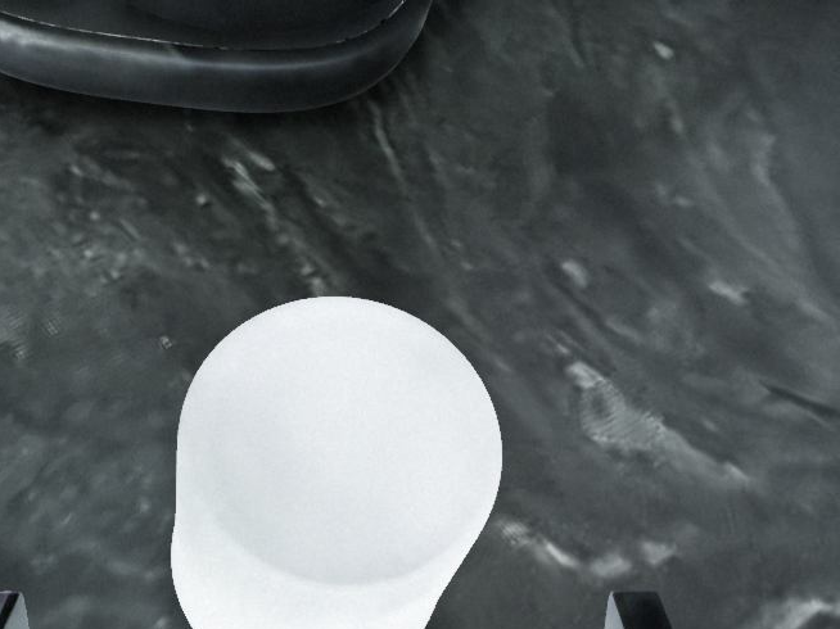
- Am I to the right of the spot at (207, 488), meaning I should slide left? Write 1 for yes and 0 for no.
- 1
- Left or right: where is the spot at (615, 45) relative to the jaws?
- Right
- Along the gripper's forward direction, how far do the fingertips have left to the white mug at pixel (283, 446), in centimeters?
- 4.0 cm
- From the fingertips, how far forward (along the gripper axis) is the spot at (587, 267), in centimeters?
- 17.3 cm
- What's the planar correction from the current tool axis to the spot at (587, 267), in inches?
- Right: 3.2 in, then down: 0.6 in
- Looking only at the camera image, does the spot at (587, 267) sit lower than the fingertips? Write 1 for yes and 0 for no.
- 0
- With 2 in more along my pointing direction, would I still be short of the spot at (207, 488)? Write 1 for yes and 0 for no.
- 0
